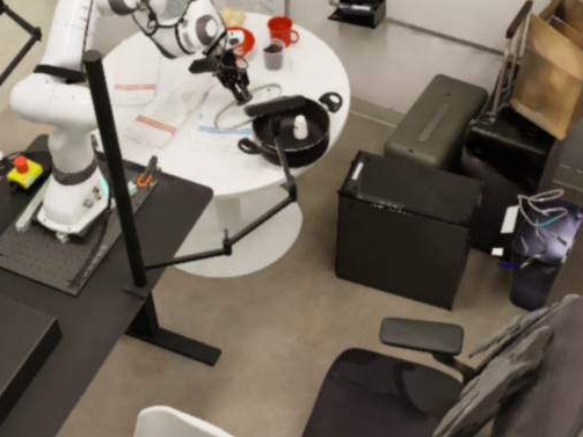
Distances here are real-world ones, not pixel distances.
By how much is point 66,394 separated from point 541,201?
5.919ft

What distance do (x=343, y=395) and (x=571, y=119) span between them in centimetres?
116.6

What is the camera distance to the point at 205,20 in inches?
106.85

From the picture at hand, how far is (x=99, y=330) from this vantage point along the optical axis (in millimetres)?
2330

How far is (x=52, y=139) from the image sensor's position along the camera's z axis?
2389 mm

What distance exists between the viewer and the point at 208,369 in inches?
126.38

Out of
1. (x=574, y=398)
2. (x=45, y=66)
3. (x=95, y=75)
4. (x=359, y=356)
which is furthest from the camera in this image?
(x=359, y=356)

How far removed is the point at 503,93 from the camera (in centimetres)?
327.1

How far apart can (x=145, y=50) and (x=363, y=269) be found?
1.108 meters

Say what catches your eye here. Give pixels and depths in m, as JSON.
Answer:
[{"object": "yellow emergency stop box", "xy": [29, 180], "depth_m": 2.612}, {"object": "carton", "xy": [553, 45], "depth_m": 2.835}, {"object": "white towel", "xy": [174, 111], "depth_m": 3.033}]

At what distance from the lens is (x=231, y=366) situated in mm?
3215

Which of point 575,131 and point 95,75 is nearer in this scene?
point 95,75

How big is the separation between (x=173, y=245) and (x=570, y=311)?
1039mm

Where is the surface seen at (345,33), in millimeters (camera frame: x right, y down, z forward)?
(219, -749, 3759)

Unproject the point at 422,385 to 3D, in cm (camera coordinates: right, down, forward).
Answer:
(37.3, 47.7, 264.0)

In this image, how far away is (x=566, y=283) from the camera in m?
3.421

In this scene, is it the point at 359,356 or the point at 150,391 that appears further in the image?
the point at 150,391

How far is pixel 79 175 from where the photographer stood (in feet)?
8.016
